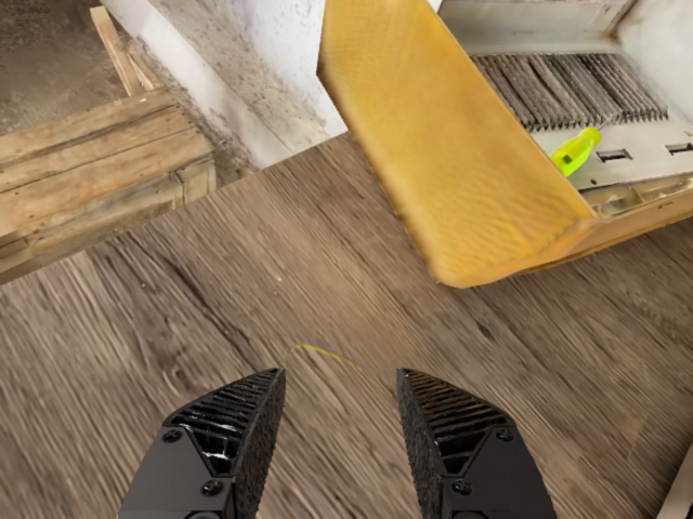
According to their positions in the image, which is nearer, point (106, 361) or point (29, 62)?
point (106, 361)

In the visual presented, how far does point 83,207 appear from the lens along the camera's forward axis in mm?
731

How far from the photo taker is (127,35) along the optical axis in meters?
1.53

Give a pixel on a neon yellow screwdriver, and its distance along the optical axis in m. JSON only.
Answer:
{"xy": [570, 162], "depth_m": 0.369}

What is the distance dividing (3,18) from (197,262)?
5.414 feet

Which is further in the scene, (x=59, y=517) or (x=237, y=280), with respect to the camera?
(x=237, y=280)

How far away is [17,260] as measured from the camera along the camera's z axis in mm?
702

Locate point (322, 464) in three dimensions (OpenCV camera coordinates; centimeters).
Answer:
(-1.4, 11.6, 26.8)

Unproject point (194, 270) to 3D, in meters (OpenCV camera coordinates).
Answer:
(-0.101, 0.008, 0.314)

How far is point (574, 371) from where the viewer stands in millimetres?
334

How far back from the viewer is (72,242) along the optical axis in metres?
0.75

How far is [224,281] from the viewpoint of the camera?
314 millimetres

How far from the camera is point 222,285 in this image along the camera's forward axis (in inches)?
12.29

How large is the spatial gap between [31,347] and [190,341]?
85 mm

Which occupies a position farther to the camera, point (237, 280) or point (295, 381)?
point (237, 280)

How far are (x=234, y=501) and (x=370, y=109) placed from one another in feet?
1.01

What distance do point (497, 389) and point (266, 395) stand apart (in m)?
0.21

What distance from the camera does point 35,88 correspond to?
133.6 centimetres
